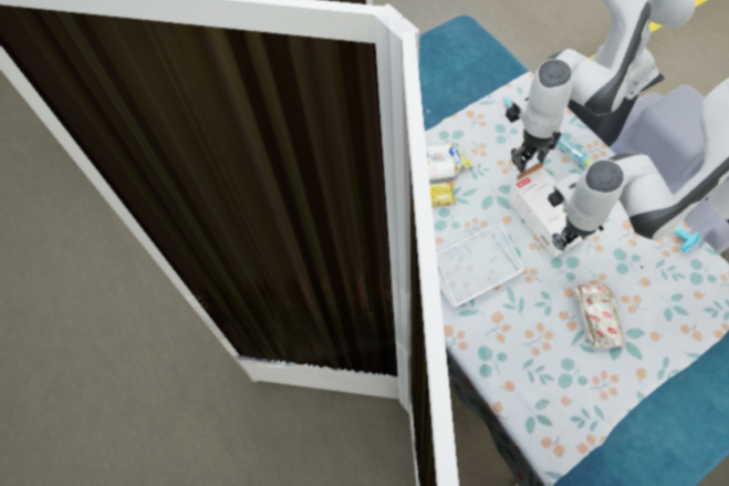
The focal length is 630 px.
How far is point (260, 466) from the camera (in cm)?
197.8
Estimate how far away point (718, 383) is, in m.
1.449
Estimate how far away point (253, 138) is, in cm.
88.3
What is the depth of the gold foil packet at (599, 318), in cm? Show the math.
Real size ~ 15.5 cm
Edges: (592, 284), (605, 348)
Apparent size = sqrt((605 - 592)**2 + (348 - 284)**2) = 65 px
Distance = focal length * real size / apparent size = 630 * 15.5 / 65 = 150.2 cm
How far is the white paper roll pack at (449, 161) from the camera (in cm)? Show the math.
Real size ~ 9.2 cm
Edges: (447, 145), (451, 177)
Apparent size = sqrt((451 - 447)**2 + (177 - 145)**2) = 32 px
Distance = focal length * real size / apparent size = 630 * 9.2 / 32 = 181.1 cm
